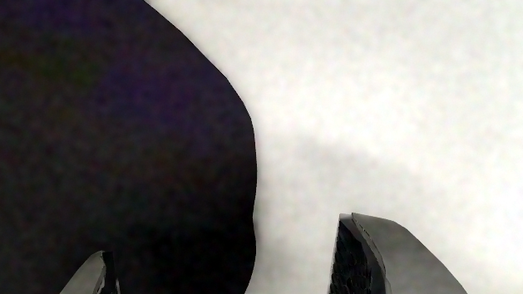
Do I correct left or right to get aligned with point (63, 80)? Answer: Left
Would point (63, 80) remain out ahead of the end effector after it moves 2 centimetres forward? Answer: No
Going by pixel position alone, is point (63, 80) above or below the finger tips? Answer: Above
